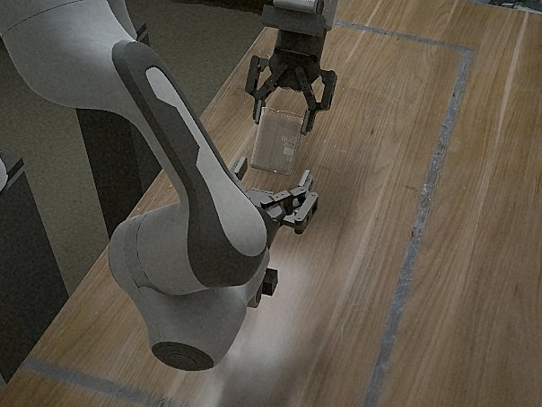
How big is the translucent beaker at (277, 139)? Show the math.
True span ≈ 9.6 cm
Endpoints: (271, 172), (283, 110)
Span in pixels = √((283 - 271)² + (172 - 110)²) = 63 px
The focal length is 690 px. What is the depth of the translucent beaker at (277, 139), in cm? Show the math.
Distance = focal length × true span / span in pixels = 690 × 9.6 / 63 = 105.1 cm
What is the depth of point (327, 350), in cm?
100.8
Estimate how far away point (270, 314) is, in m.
1.049
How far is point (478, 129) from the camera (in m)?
1.360
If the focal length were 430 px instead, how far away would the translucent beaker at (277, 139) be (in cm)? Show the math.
Distance = focal length × true span / span in pixels = 430 × 9.6 / 63 = 65.5 cm
